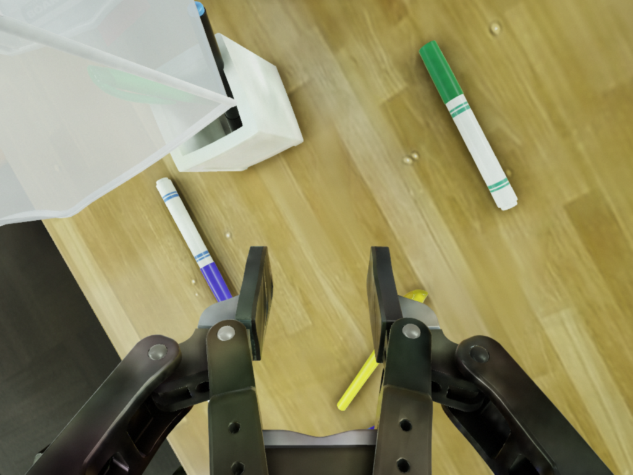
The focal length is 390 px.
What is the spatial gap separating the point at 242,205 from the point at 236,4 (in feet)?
0.564

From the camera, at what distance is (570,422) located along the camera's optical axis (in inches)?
12.72

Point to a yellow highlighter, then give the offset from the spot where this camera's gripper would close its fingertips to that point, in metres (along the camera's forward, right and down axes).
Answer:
[362, 378], offset (0.196, 0.040, 0.116)

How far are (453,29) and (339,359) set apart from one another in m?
0.292

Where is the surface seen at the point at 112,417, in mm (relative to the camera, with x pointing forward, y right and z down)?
(95, -49, 43)

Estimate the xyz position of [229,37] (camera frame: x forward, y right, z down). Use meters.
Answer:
(0.344, -0.076, -0.174)

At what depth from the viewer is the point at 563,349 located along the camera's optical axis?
0.315 meters

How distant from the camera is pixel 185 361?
0.114 m

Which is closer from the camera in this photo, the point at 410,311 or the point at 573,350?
the point at 410,311

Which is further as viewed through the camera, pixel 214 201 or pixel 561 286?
pixel 214 201

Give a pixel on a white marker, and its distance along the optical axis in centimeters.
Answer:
(495, 173), 29.2 centimeters

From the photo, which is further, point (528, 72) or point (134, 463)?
point (528, 72)

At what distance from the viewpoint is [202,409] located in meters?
0.423

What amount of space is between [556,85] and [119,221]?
0.409 m

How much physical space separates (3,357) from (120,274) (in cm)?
165.5

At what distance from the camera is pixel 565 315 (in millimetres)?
310

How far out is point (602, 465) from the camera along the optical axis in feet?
0.285

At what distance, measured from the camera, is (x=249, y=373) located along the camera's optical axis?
4.11 inches

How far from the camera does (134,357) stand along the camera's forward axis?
10.8 cm
